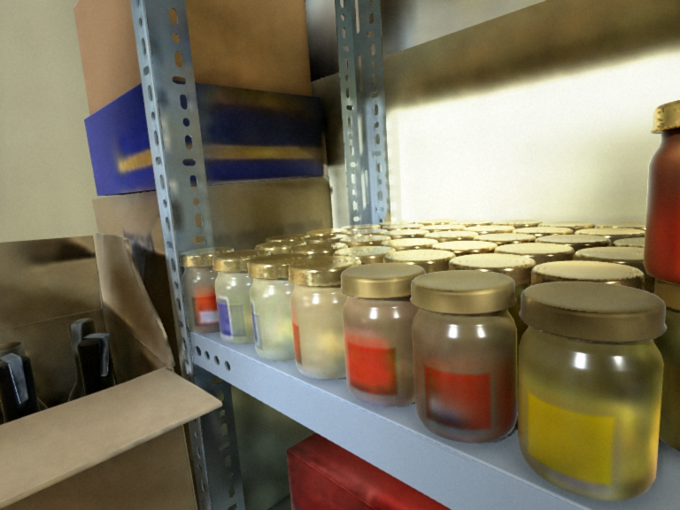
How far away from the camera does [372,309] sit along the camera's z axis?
0.228 metres

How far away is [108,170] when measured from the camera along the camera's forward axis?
670 mm

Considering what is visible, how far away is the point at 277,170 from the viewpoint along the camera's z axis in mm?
620

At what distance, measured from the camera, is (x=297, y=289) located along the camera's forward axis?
0.276 metres

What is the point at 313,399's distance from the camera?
0.268 m

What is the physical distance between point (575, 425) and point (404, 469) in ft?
0.322

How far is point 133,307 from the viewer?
45.1 cm

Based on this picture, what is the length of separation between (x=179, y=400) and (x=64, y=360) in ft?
1.394

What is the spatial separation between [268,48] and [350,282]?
20.49 inches

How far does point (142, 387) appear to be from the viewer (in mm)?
347

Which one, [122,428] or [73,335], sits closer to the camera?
[122,428]

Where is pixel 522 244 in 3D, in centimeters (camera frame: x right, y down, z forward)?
(13.3, -0.7, 30.2)

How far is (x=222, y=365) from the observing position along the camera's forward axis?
1.162 ft

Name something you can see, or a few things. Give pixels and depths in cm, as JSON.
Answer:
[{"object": "jar", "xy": [463, 383], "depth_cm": 19.0}]

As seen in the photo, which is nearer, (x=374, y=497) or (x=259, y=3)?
(x=374, y=497)

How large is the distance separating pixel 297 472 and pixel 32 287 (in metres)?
0.478

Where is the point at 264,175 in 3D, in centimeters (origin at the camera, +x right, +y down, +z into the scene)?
(-11.0, -11.6, 60.5)

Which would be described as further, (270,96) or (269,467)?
(269,467)
